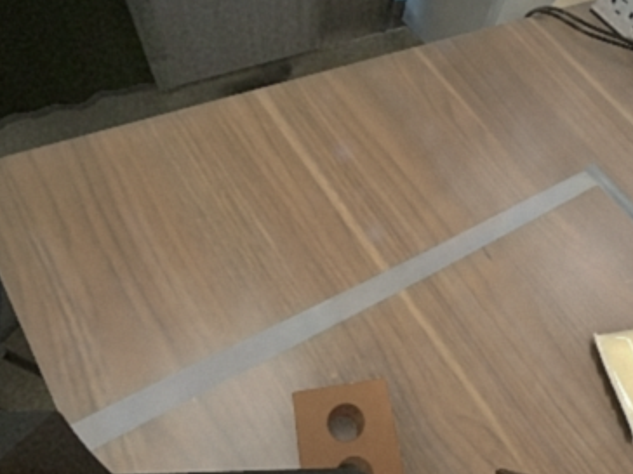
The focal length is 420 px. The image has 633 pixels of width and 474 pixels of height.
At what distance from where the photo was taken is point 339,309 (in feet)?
0.978

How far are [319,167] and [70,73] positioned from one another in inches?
56.24

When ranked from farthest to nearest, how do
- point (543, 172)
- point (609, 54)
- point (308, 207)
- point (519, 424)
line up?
point (609, 54) > point (543, 172) > point (308, 207) > point (519, 424)

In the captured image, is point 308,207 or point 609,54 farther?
point 609,54

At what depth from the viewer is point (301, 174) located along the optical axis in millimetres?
366

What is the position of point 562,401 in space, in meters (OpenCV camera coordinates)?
(0.175, 0.117, 0.258)

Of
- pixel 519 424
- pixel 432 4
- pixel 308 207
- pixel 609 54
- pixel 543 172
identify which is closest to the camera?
pixel 519 424

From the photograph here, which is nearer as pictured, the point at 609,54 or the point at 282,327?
the point at 282,327

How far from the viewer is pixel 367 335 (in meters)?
0.287

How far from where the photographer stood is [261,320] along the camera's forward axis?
0.964 ft

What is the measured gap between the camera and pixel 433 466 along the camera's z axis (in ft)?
0.779

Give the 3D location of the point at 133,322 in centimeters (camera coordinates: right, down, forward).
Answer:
(-11.3, 5.8, 29.3)

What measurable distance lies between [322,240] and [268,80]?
5.185 feet

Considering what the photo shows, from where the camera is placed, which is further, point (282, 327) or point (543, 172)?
point (543, 172)

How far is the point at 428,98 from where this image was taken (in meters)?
0.425

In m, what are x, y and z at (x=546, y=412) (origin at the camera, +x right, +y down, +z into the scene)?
(0.160, 0.122, 0.254)

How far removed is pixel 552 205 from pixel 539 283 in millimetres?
86

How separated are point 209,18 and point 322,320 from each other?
153.1 cm

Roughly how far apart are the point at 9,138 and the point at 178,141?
4.784ft

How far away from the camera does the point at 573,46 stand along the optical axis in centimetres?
49.0

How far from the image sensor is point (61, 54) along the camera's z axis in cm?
149.9

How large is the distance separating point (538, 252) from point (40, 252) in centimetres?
36.1

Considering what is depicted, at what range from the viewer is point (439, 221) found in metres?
0.344
